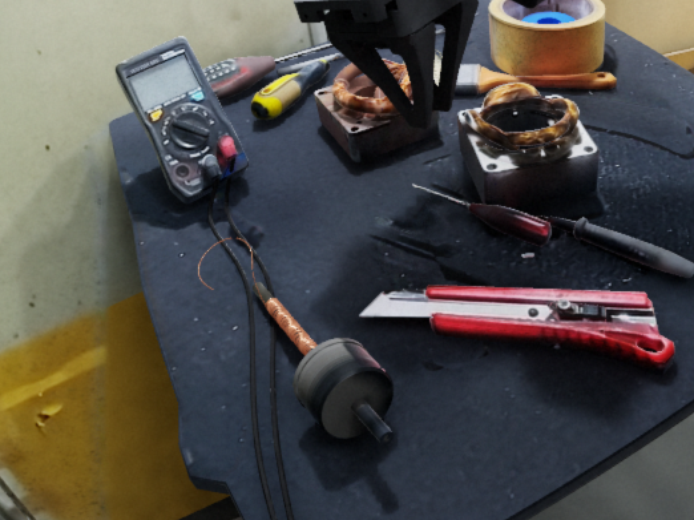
Width of the square metal stator housing located at column 537, row 153 greater than 13 centimeters?
(a) No
(b) Yes
(a)
Farther one, the motor component located at column 350, row 390 or the multimeter located at column 158, row 92?
(a) the motor component
(b) the multimeter
(b)
Camera distance of the red utility knife?
(a) 37.6 centimeters
(b) 74.4 centimeters
(c) 52.9 centimeters
(a)
How long would a straight line from the motor component located at column 350, row 390 to the multimeter located at column 158, row 92 be?
(a) 17.3 centimeters
(b) 6.0 centimeters
(c) 29.5 centimeters
(d) 10.2 centimeters
(c)
what is distance of the red screwdriver located at column 520, row 221 to the camera
(a) 94.5 centimeters
(b) 29.9 centimeters
(c) 43.8 centimeters
(d) 64.3 centimeters
(c)
